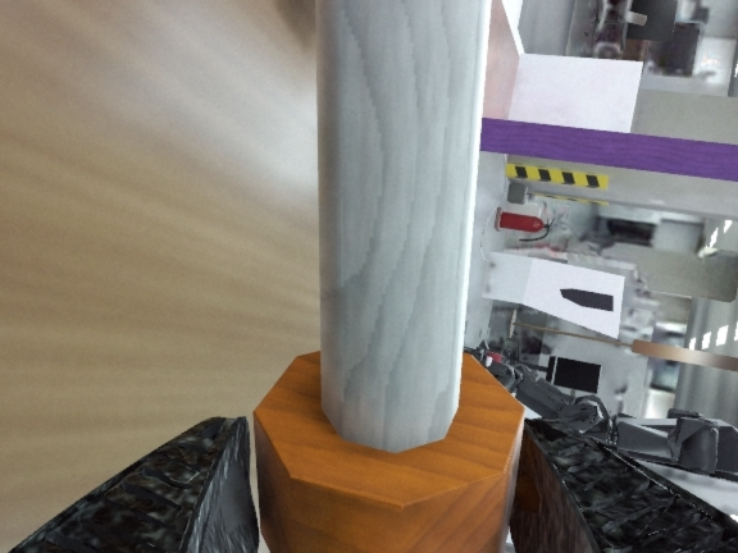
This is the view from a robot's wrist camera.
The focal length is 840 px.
* **farther from camera (the stand at 508,141 vs the point at 118,213):** the stand at 508,141
* **farther from camera (the point at 40,542 vs the point at 4,149):** the point at 4,149
* **farther from camera (the point at 162,99 vs the point at 281,369):** the point at 281,369
* **farther from camera (the point at 241,178 vs the point at 381,321):** the point at 241,178
